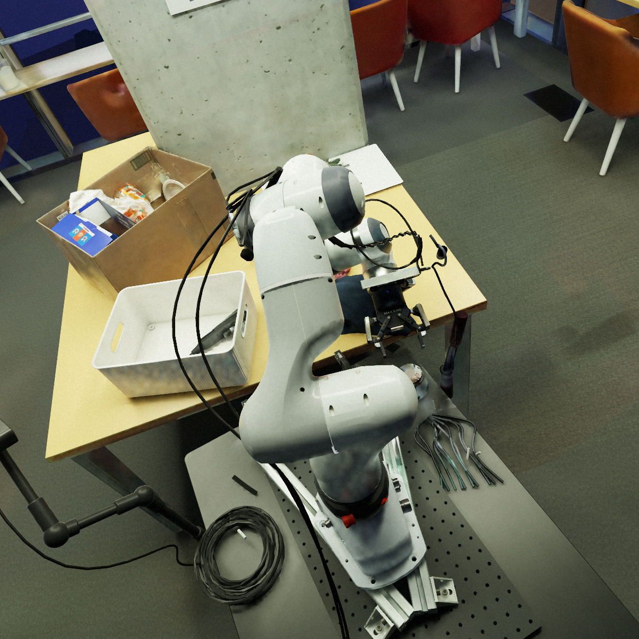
> camera distance: the surface at (251, 501) less than the chair at (606, 51)?
A. No
B. Yes
B.
> Of the surface at (466, 186) and the surface at (520, 445), which has the smaller depth?
A. the surface at (466, 186)
B. the surface at (520, 445)
B.
> What distance is the surface at (388, 183) from the camera at?
A. 5.7ft
B. 9.0ft
A.
> Compute the depth of the surface at (265, 616) in camera coordinates.
A. 6.4ft
B. 1.4ft
C. 13.5ft
D. 3.0ft
D.
> Compute the depth of the surface at (126, 433) in camera coordinates.
A. 23.5ft
B. 13.4ft
C. 4.3ft
D. 7.6ft
C.
> Roughly how far is the chair at (606, 51) from the surface at (126, 433) in the actual scene?
A. 8.1ft
B. 5.3ft
A.
> how far away is the surface at (573, 239) from the camera in this shot
A. 1.4ft
B. 2.5ft
C. 4.4ft
D. 7.9ft
D.
